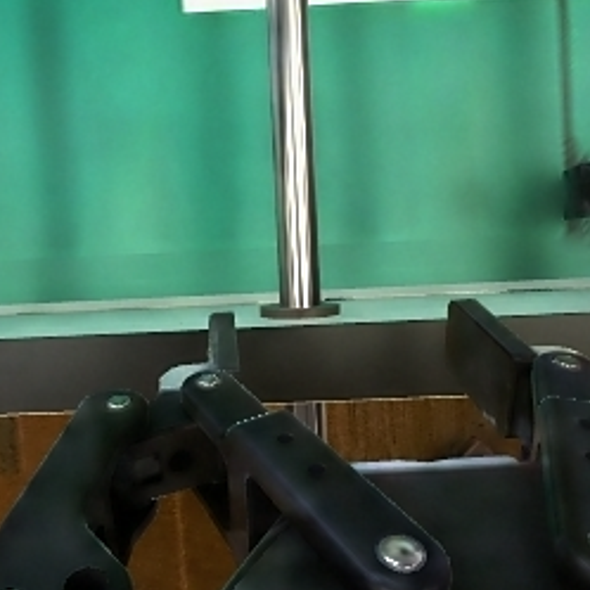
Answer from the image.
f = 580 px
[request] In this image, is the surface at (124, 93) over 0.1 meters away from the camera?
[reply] yes
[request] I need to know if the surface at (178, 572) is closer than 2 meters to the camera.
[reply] yes
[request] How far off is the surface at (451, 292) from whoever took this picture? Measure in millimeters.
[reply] ~292 millimeters
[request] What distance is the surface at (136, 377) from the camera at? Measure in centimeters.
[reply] ~19 centimeters
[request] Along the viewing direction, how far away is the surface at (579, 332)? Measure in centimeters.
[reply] ~20 centimeters
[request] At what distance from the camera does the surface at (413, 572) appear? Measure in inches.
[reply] ~3 inches
